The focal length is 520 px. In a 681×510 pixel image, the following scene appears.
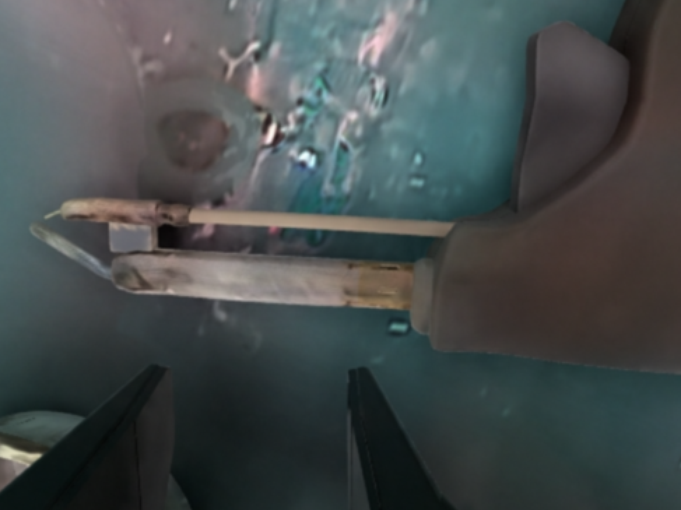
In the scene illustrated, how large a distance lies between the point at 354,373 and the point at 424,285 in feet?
0.23

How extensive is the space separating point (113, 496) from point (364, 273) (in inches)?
3.74

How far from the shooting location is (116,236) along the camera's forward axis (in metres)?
0.14

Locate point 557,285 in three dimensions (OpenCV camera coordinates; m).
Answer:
(0.052, 0.007, 0.127)

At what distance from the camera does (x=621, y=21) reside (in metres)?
0.13

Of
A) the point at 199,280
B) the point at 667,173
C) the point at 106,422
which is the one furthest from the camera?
the point at 199,280

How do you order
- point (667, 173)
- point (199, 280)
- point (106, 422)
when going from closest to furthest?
point (106, 422), point (667, 173), point (199, 280)

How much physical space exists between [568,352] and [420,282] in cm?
4.0

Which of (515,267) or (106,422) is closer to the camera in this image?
(106,422)

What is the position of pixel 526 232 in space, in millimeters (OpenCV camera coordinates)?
(44, -5, 125)

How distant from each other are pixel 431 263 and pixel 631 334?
0.05 meters

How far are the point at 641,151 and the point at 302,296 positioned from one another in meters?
0.09

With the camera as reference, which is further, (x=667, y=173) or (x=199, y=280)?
(x=199, y=280)

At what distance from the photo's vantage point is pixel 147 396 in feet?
0.20

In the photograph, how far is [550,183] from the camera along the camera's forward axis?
13.0 cm

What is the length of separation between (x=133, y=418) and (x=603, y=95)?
4.74 inches

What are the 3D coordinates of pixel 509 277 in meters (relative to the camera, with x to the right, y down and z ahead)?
(0.041, 0.005, 0.128)

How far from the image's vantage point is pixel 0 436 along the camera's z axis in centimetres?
13.6

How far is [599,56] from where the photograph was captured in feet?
0.40

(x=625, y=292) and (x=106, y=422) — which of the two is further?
(x=625, y=292)

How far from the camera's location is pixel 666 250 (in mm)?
124

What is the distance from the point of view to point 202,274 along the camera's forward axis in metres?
0.14

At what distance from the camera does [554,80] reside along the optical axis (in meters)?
0.12
